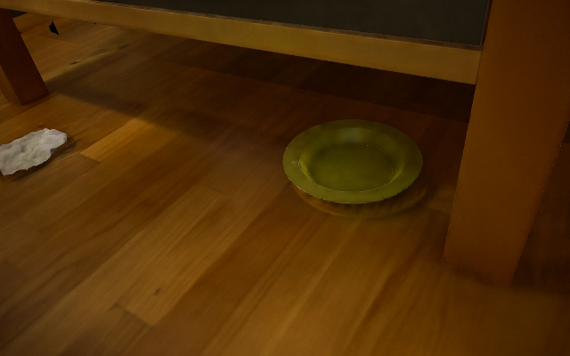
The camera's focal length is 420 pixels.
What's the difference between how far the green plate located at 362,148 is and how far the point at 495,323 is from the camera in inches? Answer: It's 8.6 inches deeper.
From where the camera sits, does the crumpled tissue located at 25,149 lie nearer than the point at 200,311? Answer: nope
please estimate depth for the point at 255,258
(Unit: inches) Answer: The camera is 18.3 inches from the point at 255,258.
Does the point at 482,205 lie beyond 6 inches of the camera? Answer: yep
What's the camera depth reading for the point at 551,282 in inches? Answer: Its depth is about 16.0 inches.
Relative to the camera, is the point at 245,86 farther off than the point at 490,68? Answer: yep
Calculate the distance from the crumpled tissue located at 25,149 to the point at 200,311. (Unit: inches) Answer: Approximately 17.6 inches.
